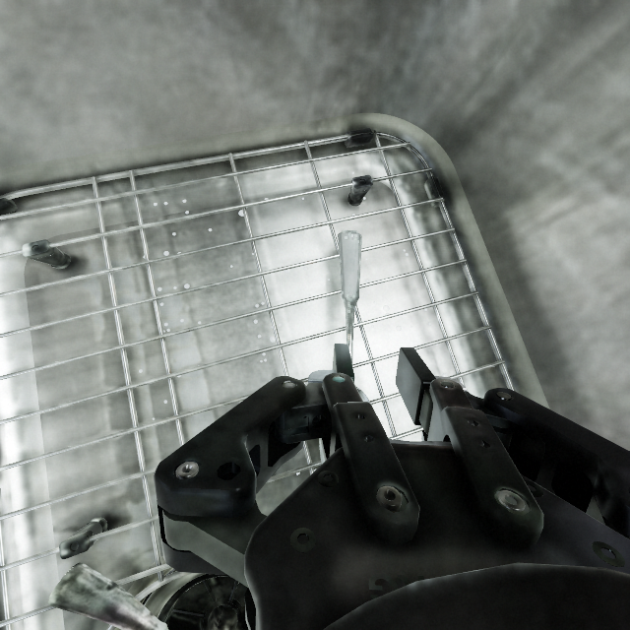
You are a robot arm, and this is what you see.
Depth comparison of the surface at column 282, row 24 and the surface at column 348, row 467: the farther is the surface at column 282, row 24.
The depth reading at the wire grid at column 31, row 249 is 22 centimetres.
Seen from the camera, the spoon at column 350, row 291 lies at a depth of 23 centimetres.
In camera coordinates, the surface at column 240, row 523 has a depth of 7 centimetres.
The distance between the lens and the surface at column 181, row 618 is 24 centimetres.
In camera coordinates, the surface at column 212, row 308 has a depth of 25 centimetres.
